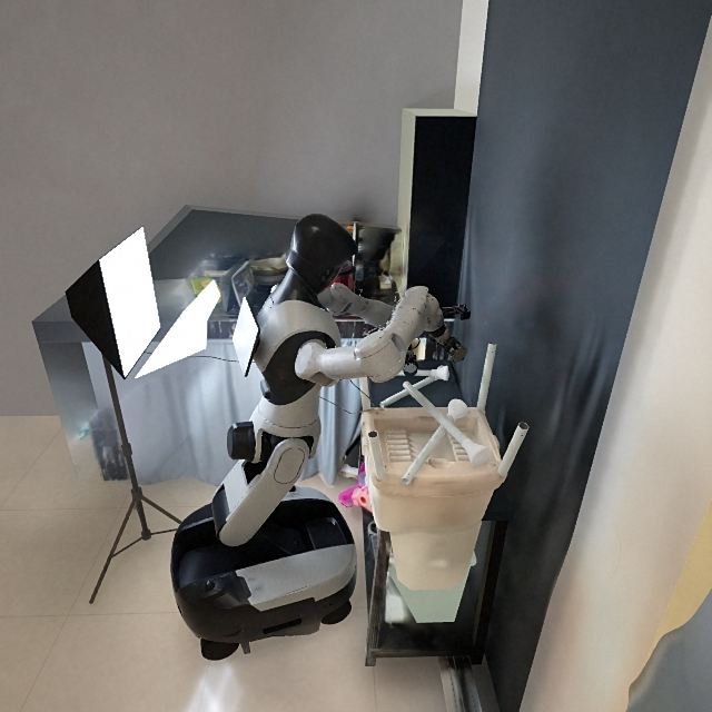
Q: Range to the cabinet seen at <439, 183>?
A: From the viewpoint of this photo, the cabinet seen at <439, 183> is 2.3 meters away.
Q: Is the spot at <315, 562> more distant from the camera than 4.1 meters?
A: no
Q: From this vantage point, how far off is the spot at <324, 516>?
A: The estimated depth of the spot at <324, 516> from the camera is 2.4 meters.
Q: For this image, determine the depth of the spot at <441, 273>.
A: From the viewpoint of this photo, the spot at <441, 273> is 2.5 meters away.
